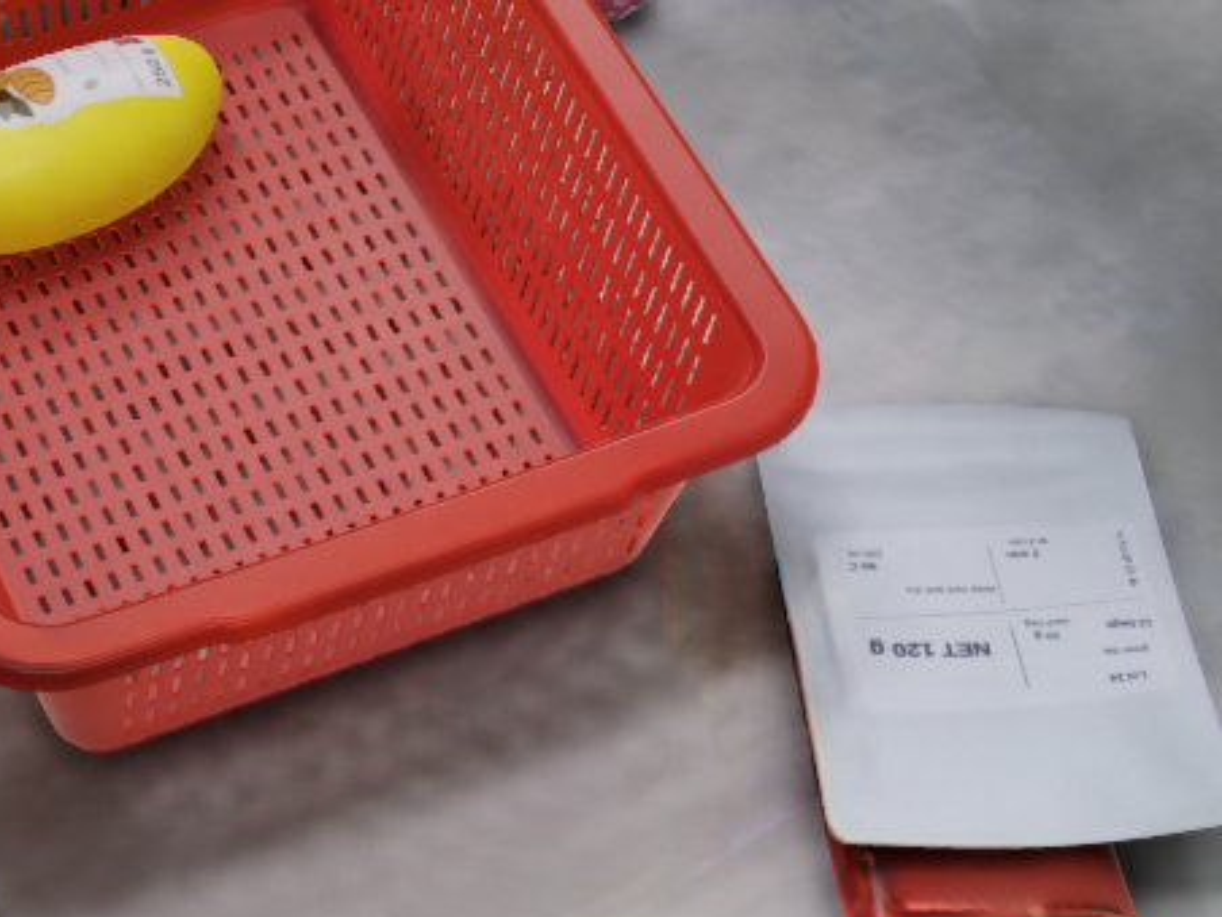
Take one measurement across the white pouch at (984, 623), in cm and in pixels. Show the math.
Physical size ~ 12.1 cm
Edge pixels: (794, 659), (1176, 587)
Apparent size = sqrt((1176 - 794)**2 + (659 - 587)**2) = 389 px
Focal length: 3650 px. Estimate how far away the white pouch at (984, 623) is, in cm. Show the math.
Distance from the camera = focal length * physical size / apparent size = 3650 * 12.1 / 389 = 113.5 cm
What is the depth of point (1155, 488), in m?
1.160
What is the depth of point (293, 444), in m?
1.151
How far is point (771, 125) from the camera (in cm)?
125.0
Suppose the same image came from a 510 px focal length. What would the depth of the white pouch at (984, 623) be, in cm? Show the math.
Distance from the camera = focal length * physical size / apparent size = 510 * 12.1 / 389 = 15.9 cm
